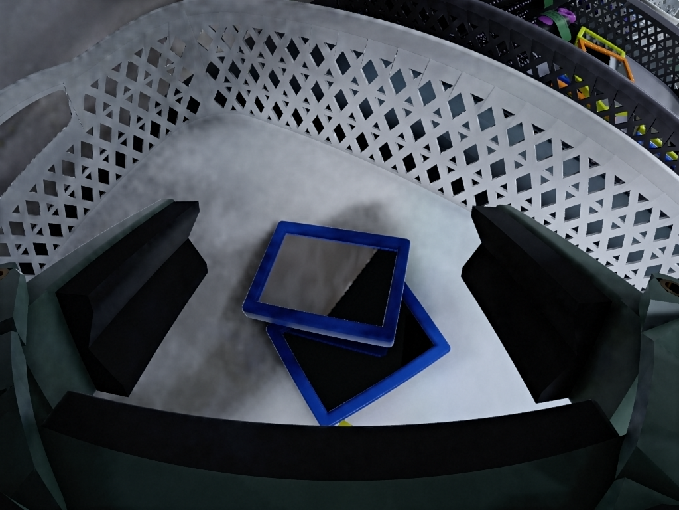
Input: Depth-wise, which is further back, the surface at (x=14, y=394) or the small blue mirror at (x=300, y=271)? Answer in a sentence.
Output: Seen from the camera, of the surface at (x=14, y=394) and the small blue mirror at (x=300, y=271) the further one is the small blue mirror at (x=300, y=271).
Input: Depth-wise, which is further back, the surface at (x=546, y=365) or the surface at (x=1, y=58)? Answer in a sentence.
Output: Seen from the camera, of the surface at (x=546, y=365) and the surface at (x=1, y=58) the further one is the surface at (x=1, y=58).
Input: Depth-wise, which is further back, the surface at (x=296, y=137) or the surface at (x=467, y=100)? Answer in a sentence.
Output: Seen from the camera, of the surface at (x=296, y=137) and the surface at (x=467, y=100) the further one is the surface at (x=296, y=137).
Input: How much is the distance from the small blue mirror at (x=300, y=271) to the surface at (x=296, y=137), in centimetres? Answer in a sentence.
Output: The small blue mirror at (x=300, y=271) and the surface at (x=296, y=137) sit about 8 cm from each other.
